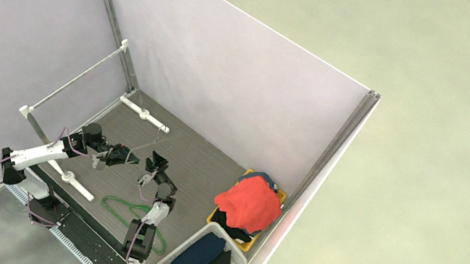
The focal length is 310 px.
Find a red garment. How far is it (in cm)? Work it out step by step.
Pixel: (253, 205)
Opposite edges: (226, 221), (274, 191)
Apparent size = √((274 − 226)² + (221 − 191)²) = 57 px
Physical size ≈ 27.5 cm
Depth = focal length × physical size / apparent size = 310 × 27.5 / 57 = 149.6 cm
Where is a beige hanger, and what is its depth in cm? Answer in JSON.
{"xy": [161, 141], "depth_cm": 141.7}
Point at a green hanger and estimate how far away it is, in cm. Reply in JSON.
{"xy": [145, 207], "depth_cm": 157.6}
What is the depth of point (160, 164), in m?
1.34
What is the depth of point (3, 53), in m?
1.23
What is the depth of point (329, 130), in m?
1.10
